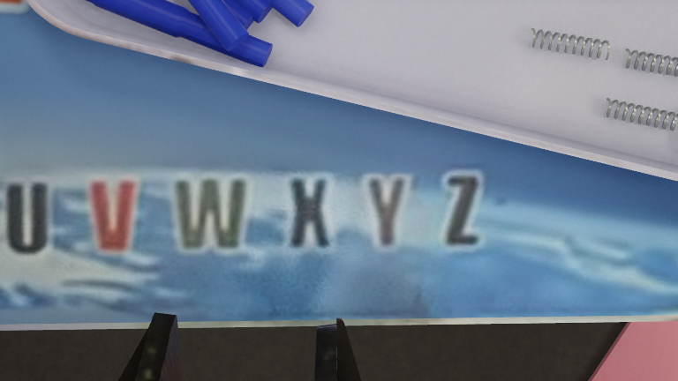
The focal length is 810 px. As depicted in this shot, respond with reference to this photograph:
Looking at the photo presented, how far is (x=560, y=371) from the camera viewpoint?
1.322ft

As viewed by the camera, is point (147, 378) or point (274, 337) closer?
point (147, 378)

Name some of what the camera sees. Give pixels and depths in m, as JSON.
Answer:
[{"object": "blue stepped cylinder", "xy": [216, 15], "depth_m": 0.177}, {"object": "small silver spring", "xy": [567, 45], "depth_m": 0.183}, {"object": "loose silver spring", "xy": [666, 114], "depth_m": 0.183}]

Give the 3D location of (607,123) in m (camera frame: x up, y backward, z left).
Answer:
(0.016, -0.187, -0.062)

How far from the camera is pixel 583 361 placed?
0.402 m

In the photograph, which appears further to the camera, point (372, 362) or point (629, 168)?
point (372, 362)

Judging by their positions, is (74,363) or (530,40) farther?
(74,363)

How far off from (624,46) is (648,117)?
0.017 meters

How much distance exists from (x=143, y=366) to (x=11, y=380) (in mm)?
372

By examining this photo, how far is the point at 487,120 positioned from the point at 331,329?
0.317ft

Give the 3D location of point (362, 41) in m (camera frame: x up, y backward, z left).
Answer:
(0.035, -0.187, -0.005)

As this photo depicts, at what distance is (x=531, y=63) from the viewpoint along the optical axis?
0.187 meters

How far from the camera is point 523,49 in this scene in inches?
7.36

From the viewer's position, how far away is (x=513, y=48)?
0.614 feet

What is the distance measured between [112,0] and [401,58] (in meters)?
0.067

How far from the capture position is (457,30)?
187 mm

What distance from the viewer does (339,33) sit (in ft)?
0.615

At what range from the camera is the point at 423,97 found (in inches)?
7.35
